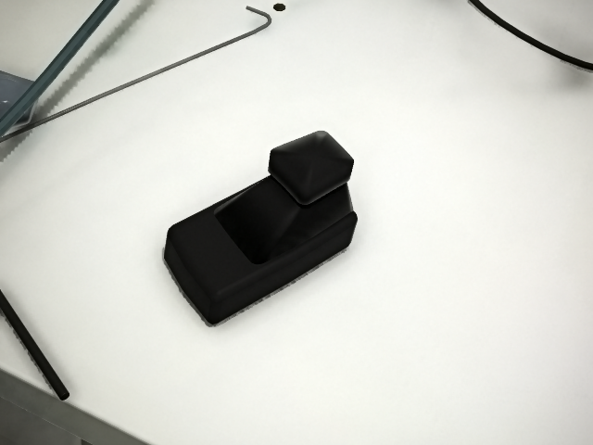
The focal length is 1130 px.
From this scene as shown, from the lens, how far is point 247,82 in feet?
2.60

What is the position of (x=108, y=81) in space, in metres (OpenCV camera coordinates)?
(-0.131, -0.098, 0.789)

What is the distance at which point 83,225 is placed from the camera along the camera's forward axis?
70.4 centimetres

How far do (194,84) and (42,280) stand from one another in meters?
0.19

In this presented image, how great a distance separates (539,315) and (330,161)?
0.15 m

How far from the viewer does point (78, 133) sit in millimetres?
755

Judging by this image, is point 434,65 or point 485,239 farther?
point 434,65

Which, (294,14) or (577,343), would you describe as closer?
(577,343)

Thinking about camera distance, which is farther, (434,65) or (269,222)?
(434,65)

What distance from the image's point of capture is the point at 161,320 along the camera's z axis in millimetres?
660

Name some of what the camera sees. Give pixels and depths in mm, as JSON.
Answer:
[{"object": "black rod", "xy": [64, 396], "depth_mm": 619}, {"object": "black block", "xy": [292, 201], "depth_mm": 670}]

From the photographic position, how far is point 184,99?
0.78 meters

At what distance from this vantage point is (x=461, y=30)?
2.757 ft

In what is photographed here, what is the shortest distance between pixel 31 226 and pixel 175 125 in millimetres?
123

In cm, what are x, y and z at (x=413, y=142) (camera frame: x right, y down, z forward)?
(7.9, -5.4, 76.3)

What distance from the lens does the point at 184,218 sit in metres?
0.71

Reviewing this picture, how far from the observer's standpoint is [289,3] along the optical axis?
852 millimetres

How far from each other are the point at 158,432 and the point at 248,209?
0.14m
